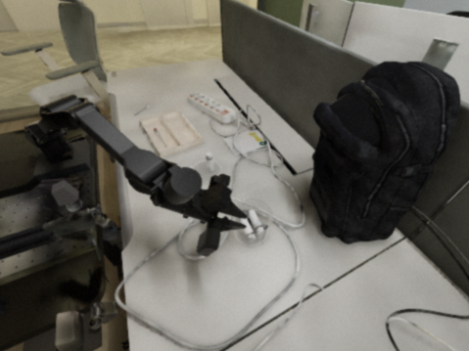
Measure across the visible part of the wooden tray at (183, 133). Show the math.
Real size ≈ 19.1 cm
Edge pixels: (148, 138), (190, 123)
Size in the image = √((190 − 148)² + (138 − 123)²) = 45 px
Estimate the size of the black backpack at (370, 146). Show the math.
Real size ≈ 48.8 cm
Edge pixels: (323, 233), (417, 61)
Size in the image = √((417 − 323)² + (233 − 61)²) = 196 px
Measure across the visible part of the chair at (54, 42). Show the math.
Real size ≈ 72.2 cm
Edge pixels: (1, 54), (97, 33)
Size in the image = √((97 − 1)² + (54 − 33)²) = 98 px
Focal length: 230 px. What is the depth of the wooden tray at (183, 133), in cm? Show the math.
Distance from the camera = focal length × real size ÷ size in the image = 230 × 19.1 ÷ 45 = 97.6 cm
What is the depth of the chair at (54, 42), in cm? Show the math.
Distance from the camera = focal length × real size ÷ size in the image = 230 × 72.2 ÷ 98 = 169.4 cm
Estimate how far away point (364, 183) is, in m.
0.547
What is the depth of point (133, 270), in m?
0.580
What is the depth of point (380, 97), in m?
0.477
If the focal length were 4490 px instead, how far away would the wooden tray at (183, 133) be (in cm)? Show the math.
Distance from the camera = focal length × real size ÷ size in the image = 4490 × 19.1 ÷ 45 = 1905.8 cm
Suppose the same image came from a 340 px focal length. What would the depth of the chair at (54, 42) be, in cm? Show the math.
Distance from the camera = focal length × real size ÷ size in the image = 340 × 72.2 ÷ 98 = 250.5 cm
